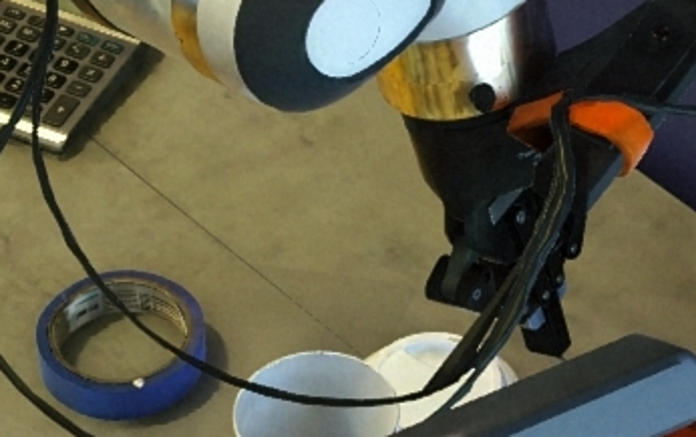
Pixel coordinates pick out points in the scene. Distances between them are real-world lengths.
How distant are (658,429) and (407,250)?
30.31 inches

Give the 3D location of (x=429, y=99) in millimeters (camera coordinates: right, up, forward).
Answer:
(38, 56, 1587)

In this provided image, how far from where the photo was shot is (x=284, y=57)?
4.873 ft

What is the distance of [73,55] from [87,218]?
0.418 ft

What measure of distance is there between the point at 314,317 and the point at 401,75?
1.246 feet

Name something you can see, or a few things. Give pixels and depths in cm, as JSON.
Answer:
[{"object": "blue masking tape", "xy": [107, 405], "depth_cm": 188.0}]

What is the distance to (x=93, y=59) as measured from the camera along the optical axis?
6.820 feet

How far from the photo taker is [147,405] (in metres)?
1.885

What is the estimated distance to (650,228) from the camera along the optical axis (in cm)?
198.3

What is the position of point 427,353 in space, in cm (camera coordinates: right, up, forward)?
(4.5, -7.6, 189.2)

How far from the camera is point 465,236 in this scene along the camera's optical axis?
5.376 ft

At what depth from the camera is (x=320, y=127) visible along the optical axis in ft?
6.740

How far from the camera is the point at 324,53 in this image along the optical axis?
1.493m

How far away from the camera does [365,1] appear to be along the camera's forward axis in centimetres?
149.4
